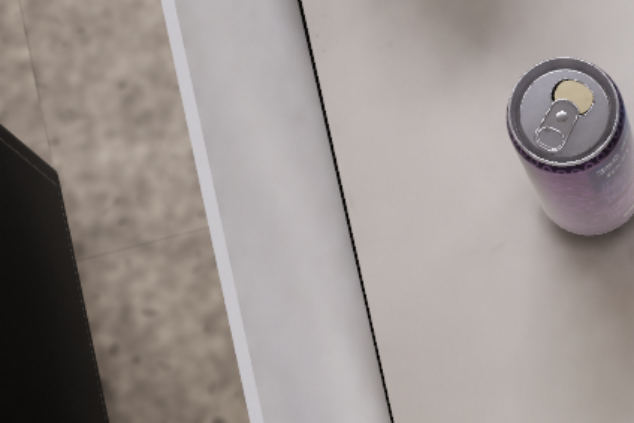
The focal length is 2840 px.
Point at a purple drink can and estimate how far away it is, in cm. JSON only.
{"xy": [574, 154], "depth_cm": 132.8}
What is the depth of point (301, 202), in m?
1.330
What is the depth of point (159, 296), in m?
2.317
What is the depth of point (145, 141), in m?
2.343
